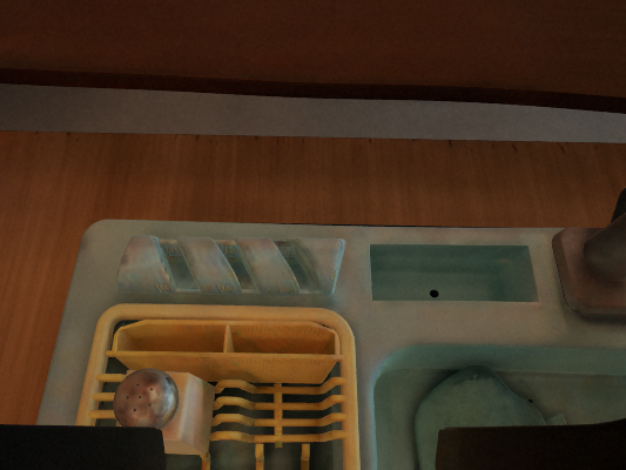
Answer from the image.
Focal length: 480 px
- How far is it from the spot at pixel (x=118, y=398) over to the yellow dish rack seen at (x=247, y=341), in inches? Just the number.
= 3.2
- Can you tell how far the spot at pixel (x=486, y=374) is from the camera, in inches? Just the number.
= 11.3
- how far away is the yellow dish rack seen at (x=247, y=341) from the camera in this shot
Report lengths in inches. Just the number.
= 10.2
